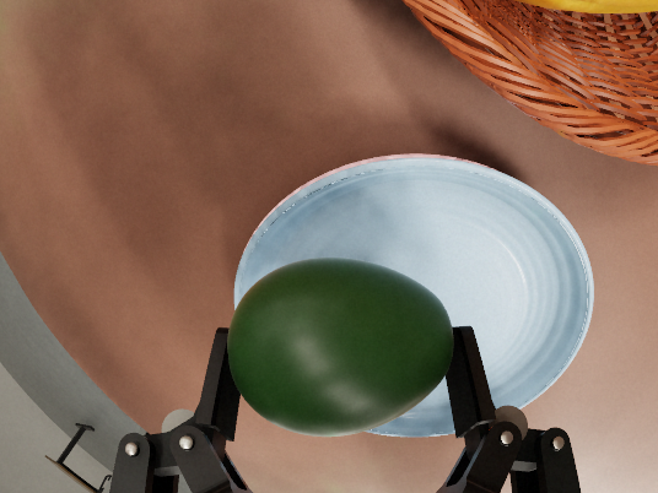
Operator: Work out how much farther pixel x=486, y=325 lies from the camera than the green avocado seen at x=372, y=341 does. A rough figure will do.
Robot: 8 cm
Operator: what is distance of pixel x=441, y=142 to the camera
A rough figure will do.
Robot: 15 cm
Operator: Where along the depth axis is pixel x=555, y=229, counting from the camera? A rough figure will do.
Robot: 12 cm
Operator: Tell me if pixel x=485, y=107 is beyond 20 cm from the camera.
Robot: Nope
Operator: please estimate depth for pixel x=264, y=341
A rough figure will do.
Robot: 9 cm
